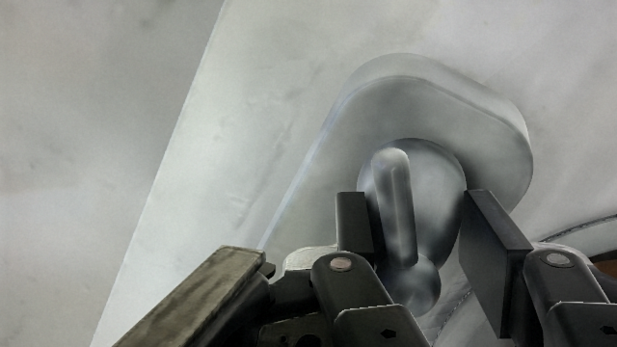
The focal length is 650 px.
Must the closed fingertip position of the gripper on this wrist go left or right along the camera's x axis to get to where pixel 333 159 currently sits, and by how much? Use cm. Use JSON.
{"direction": "left", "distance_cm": 2.0}

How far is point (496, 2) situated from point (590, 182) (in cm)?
6.2

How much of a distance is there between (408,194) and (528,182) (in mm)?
59

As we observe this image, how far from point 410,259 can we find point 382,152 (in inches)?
0.99

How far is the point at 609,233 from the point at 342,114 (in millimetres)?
91

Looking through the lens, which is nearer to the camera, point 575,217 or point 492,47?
point 492,47

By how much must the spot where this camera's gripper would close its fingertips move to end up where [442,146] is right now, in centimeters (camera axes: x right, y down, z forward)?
(0.9, -2.1, 0.2)

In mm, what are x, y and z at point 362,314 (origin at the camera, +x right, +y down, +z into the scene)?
(9, 22, 102)

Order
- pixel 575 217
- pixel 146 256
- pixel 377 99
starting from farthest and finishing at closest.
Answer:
pixel 146 256, pixel 575 217, pixel 377 99

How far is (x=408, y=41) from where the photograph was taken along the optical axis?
179mm

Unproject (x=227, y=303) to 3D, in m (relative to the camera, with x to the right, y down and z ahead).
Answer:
(-0.014, 0.022, 0.109)

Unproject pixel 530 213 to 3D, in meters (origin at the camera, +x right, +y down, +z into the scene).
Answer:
(0.068, 0.012, 0.200)

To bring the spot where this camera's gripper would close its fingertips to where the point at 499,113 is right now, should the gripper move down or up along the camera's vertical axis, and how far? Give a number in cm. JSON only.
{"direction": "up", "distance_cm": 3.0}

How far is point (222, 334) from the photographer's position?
10.9 cm

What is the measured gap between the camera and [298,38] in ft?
0.602

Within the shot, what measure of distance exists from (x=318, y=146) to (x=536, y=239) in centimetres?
7.8

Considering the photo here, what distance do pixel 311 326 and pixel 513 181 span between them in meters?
0.083

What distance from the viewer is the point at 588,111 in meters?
0.181

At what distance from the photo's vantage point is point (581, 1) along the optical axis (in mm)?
167

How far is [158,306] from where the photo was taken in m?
0.105

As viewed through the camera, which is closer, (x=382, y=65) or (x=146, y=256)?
(x=382, y=65)

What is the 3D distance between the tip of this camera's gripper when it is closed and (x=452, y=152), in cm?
2.3

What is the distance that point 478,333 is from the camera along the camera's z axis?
26.8 cm

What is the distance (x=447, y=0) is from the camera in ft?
0.563

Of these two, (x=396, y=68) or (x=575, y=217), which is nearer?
(x=396, y=68)

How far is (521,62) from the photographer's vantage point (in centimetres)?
17.7

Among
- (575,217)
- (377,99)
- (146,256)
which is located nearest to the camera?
(377,99)
